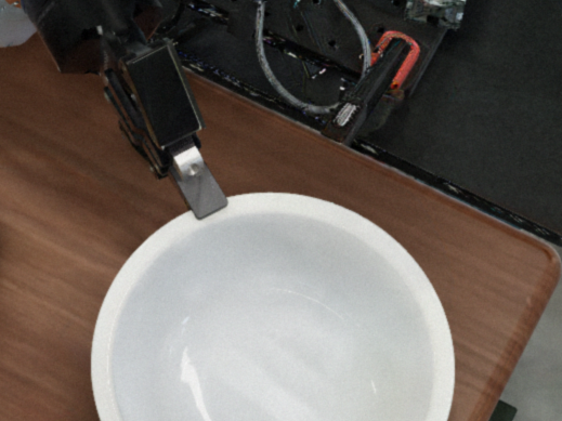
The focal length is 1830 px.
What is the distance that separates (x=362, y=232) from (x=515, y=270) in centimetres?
12.9

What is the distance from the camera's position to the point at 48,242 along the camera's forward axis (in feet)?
3.813

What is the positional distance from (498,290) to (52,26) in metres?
0.323

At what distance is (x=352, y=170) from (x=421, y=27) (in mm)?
141

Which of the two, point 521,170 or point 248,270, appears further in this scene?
point 521,170

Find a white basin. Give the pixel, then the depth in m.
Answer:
(220, 333), 1.127 m

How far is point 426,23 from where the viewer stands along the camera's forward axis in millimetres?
1275

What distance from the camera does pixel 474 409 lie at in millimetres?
1122

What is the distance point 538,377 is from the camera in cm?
195.0

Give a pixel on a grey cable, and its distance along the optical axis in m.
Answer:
[270, 76], 1.227 m

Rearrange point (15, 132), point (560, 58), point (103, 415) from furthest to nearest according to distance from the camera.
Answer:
point (560, 58) > point (15, 132) > point (103, 415)

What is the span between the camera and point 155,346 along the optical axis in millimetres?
1107

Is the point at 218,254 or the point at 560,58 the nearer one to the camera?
the point at 218,254

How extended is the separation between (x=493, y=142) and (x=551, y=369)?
750 millimetres

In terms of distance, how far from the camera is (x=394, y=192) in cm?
118.3

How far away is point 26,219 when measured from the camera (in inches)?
46.01

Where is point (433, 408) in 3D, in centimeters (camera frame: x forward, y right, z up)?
(104.9, 8.8, -11.4)

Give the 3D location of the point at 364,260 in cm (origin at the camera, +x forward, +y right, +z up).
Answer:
(109.8, 5.0, -3.0)

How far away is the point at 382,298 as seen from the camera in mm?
1103
